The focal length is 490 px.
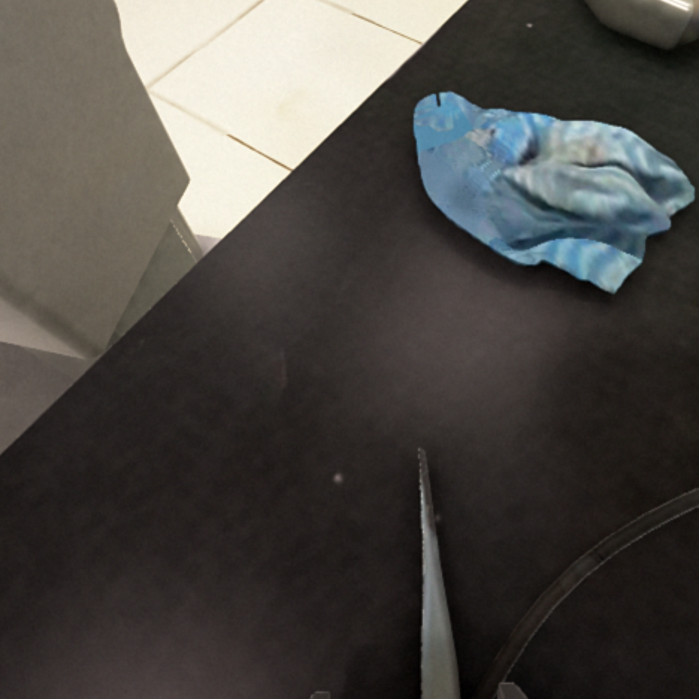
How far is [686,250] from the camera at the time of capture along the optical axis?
0.15 m

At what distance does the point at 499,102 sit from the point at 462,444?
133 millimetres

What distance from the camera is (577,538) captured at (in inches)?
4.75

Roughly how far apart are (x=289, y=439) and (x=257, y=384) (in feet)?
0.06

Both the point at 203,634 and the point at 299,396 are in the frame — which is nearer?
the point at 203,634

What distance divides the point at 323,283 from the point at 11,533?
103mm

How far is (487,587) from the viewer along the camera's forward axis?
0.12 m

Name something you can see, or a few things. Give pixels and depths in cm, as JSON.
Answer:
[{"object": "blue cloth", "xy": [510, 178], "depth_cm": 15.6}, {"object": "tweezers", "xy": [436, 683], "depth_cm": 10.7}]

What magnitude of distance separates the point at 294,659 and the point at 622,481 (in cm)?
9.0

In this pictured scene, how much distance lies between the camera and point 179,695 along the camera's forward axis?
115 millimetres

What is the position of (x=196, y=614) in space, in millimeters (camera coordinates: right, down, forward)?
(-35, 61, 121)

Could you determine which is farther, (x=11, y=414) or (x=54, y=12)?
(x=11, y=414)

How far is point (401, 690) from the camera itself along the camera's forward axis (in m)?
0.11

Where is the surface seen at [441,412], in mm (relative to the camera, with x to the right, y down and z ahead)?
(26, 17, 136)

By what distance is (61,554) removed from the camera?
12.9 centimetres

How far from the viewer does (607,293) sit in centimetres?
14.7

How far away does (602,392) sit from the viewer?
0.442ft

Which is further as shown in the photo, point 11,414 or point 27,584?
point 11,414
